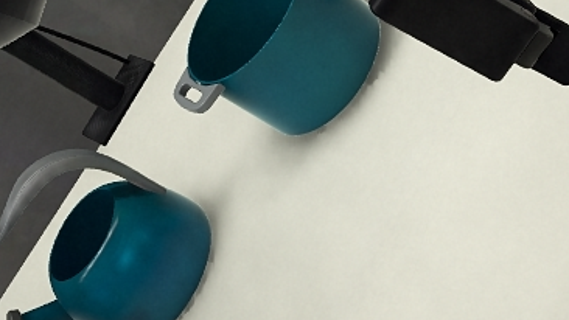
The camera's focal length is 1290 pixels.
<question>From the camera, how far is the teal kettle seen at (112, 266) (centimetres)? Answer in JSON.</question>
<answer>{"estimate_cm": 87.0}</answer>
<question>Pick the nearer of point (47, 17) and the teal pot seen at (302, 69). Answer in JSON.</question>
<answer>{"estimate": "teal pot seen at (302, 69)"}</answer>
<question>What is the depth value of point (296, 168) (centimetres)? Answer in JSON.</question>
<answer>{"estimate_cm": 87.2}</answer>
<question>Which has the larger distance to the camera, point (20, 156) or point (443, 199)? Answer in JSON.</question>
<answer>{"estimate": "point (20, 156)"}</answer>
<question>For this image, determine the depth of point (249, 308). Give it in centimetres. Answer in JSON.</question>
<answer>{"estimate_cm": 83.3}</answer>
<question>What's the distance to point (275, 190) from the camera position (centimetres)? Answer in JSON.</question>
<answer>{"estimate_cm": 87.7}</answer>
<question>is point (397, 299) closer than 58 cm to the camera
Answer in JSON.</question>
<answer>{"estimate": false}</answer>
